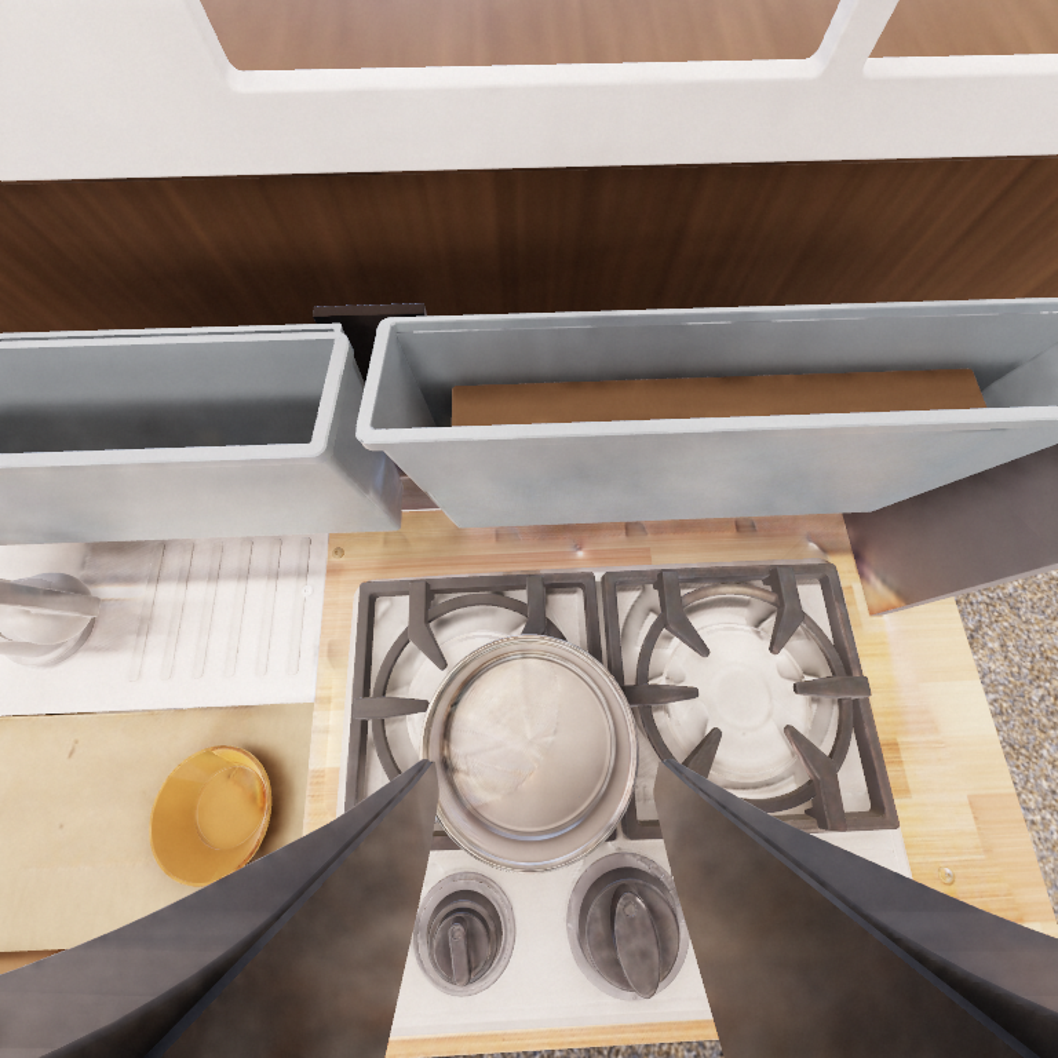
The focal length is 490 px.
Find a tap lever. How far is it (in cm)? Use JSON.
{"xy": [51, 612], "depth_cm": 24.0}
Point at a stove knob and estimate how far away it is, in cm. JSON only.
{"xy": [642, 920], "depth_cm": 22.2}
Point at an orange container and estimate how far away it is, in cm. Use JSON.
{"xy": [210, 794], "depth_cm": 34.8}
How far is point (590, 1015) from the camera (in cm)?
22.8
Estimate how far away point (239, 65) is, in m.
0.232
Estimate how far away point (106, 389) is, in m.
0.181
